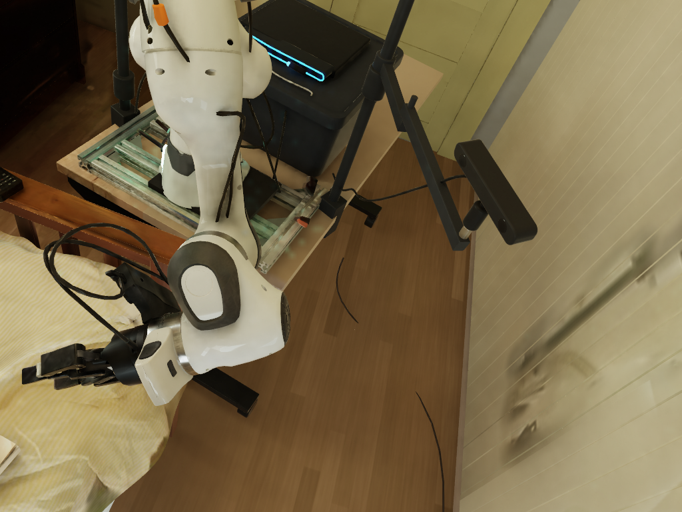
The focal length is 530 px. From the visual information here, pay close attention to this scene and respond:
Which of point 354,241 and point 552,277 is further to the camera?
point 354,241

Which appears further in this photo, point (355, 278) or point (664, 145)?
point (355, 278)

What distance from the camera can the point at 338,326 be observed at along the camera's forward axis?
2107mm

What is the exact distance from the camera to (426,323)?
88.22 inches

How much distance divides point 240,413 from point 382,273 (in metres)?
0.91

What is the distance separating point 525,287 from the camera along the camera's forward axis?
185.4 cm

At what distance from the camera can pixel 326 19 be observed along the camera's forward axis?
142.3 centimetres

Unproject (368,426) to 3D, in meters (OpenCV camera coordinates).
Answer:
(0.098, 0.604, 1.877)

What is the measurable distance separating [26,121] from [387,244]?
1666mm

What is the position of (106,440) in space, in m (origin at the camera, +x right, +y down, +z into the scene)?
(-0.407, 0.320, 0.919)

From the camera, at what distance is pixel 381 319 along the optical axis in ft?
7.18

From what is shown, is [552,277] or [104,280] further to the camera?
[552,277]

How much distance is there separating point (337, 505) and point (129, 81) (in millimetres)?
1367

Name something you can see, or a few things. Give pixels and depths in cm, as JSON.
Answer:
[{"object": "flat black box", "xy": [286, 27], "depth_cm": 134.1}]

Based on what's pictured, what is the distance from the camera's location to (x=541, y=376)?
1.53 metres

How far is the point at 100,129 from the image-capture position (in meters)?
2.43

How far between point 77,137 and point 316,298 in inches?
50.99

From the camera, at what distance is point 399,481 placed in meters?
1.78
